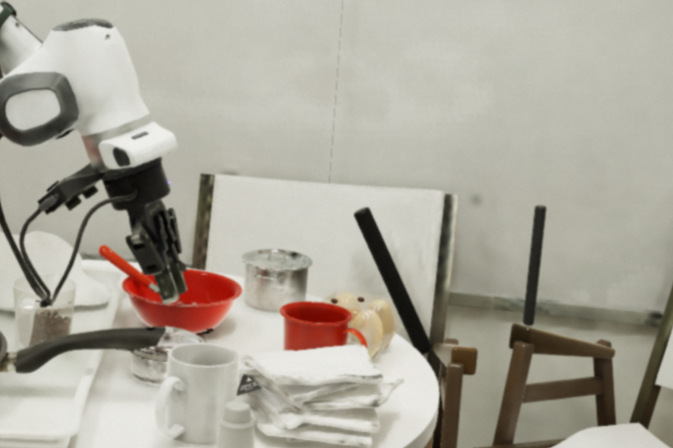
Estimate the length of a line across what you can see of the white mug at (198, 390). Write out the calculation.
True size ≈ 12.5 cm
Edges: (185, 443), (210, 343)
Apparent size = √((210 − 185)² + (443 − 343)²) = 103 px
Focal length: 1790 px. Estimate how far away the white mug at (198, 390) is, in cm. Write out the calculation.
Depth = focal length × true size ÷ apparent size = 1790 × 12.5 ÷ 103 = 217.2 cm
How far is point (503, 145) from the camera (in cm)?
312.1
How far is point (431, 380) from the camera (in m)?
2.323
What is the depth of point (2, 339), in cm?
217.9
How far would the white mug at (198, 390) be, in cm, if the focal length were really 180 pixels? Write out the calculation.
Depth = focal length × true size ÷ apparent size = 180 × 12.5 ÷ 103 = 21.8 cm
